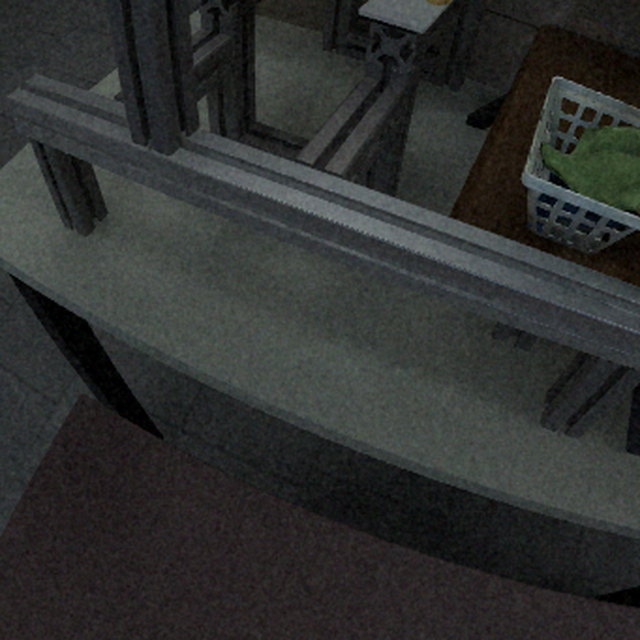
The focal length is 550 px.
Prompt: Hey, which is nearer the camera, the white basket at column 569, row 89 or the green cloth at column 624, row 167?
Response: The green cloth.

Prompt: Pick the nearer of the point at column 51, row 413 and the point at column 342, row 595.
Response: The point at column 342, row 595.

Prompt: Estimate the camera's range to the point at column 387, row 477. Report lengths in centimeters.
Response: 115.6 centimetres.

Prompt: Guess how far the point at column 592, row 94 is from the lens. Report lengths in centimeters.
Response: 38.8 centimetres.

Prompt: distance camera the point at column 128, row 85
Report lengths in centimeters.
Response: 33.2 centimetres.

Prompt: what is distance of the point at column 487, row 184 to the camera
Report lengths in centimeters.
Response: 41.4 centimetres.

